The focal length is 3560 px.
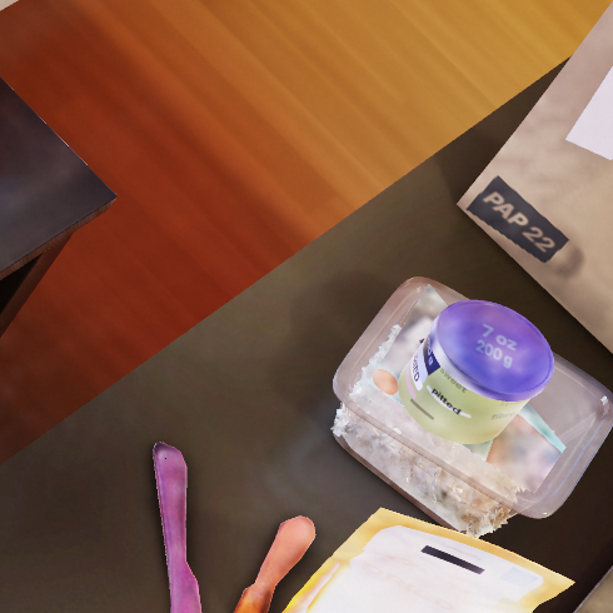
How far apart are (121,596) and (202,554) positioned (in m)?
0.08

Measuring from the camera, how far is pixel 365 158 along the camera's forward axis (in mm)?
3830

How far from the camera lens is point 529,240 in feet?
8.76

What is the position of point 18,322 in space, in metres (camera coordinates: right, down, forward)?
(-0.280, 0.015, 3.460)

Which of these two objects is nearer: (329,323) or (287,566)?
(287,566)

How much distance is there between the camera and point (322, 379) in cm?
252.3

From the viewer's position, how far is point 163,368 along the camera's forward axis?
2.46 m

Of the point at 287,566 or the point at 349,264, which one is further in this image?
the point at 349,264

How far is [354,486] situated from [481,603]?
21.3cm

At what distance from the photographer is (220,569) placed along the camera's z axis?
7.794ft

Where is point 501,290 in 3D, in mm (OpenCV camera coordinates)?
(146, -12, 2664)

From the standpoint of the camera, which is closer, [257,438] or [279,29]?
[257,438]

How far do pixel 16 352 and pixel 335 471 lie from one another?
100.8 centimetres

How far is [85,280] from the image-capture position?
3534 mm

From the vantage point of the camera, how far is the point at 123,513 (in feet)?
7.76

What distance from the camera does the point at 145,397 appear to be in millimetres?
2435

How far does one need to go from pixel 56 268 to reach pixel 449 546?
133.7cm

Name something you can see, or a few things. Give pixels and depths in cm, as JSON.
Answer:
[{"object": "purple plastic knife", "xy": [179, 586], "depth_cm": 234.5}, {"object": "green tub", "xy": [499, 347], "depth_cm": 243.8}]
